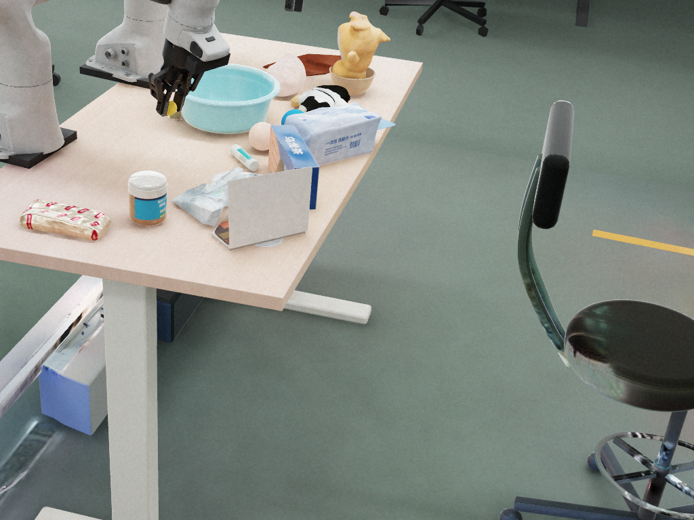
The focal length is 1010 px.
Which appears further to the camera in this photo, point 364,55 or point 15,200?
point 364,55

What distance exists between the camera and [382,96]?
2518 millimetres

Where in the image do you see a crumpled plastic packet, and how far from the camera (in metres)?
[202, 206], 1.866 metres

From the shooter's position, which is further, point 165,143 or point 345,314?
point 345,314

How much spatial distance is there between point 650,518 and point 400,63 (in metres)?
1.32

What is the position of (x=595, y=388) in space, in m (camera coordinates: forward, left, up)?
(1.997, -0.489, -0.253)

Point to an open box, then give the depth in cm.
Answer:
[277,214], 182.0 cm

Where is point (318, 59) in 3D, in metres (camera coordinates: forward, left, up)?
(2.707, 0.075, 0.536)

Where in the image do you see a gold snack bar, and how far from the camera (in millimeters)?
(43, 217), 1788 millimeters

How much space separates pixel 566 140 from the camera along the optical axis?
188.0 cm

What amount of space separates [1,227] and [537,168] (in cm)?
99.3

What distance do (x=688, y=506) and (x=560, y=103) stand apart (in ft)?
3.23

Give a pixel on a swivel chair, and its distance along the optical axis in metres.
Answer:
(629,363), 1.978 metres

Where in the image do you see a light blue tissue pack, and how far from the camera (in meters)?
[318,131], 2.080 meters

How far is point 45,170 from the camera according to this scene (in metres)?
2.01

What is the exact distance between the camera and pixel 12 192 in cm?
191.8

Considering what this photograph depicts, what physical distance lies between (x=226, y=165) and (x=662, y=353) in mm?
960

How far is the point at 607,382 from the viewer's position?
77.49 inches

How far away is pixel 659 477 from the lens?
217.9 cm

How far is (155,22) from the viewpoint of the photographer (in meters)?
2.39

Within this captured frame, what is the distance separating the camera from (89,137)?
7.084 feet
